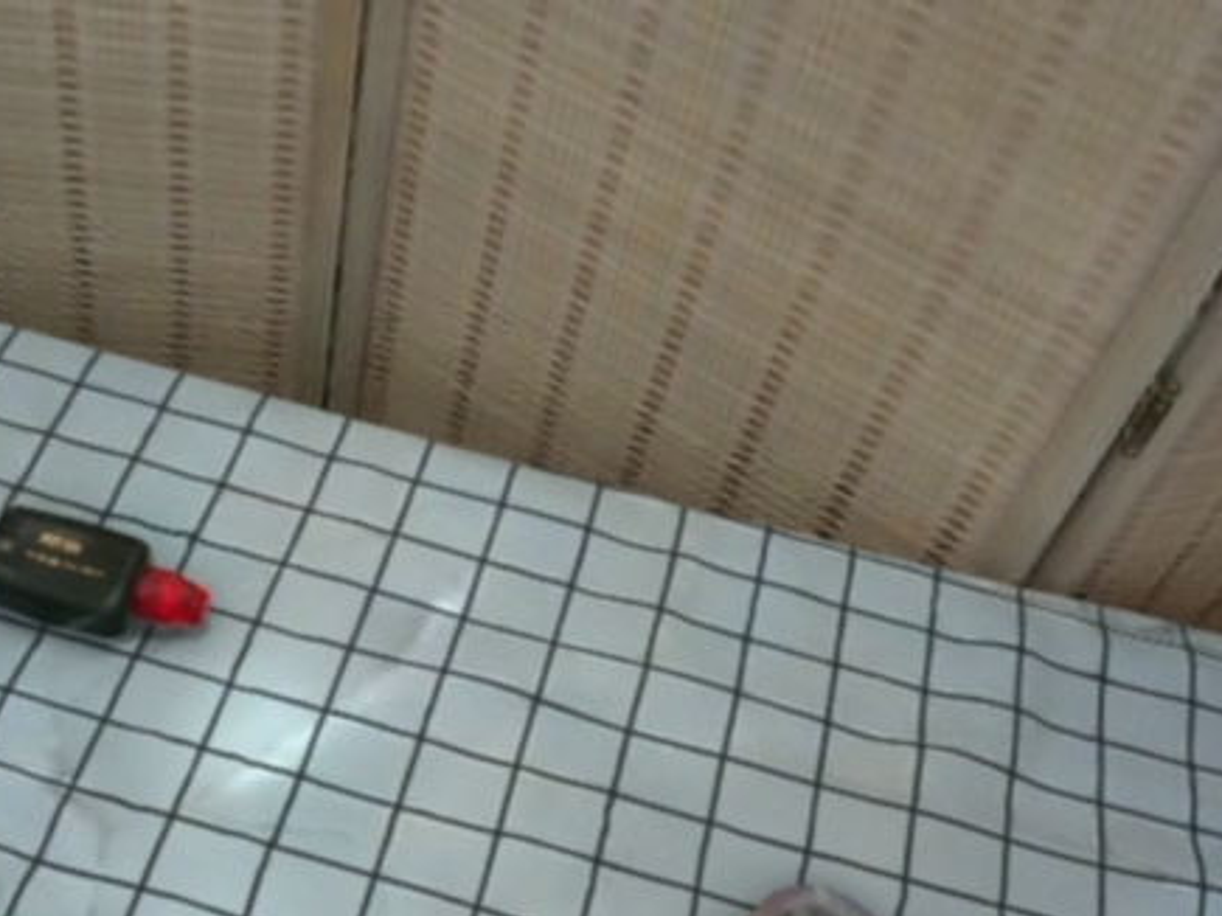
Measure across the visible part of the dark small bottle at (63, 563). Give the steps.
True span ≈ 5.2 cm
Edges: (44, 623), (78, 520)
Apparent span = √((78 - 44)² + (623 - 520)²) = 108 px
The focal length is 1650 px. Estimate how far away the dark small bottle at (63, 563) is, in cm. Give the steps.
Distance = focal length × true span / apparent span = 1650 × 5.2 / 108 = 79.4 cm
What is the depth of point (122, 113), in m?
1.01
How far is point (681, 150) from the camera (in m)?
0.89
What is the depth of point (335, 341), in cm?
115.1
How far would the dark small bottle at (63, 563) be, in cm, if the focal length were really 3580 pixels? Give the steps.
Distance = focal length × true span / apparent span = 3580 × 5.2 / 108 = 172.4 cm
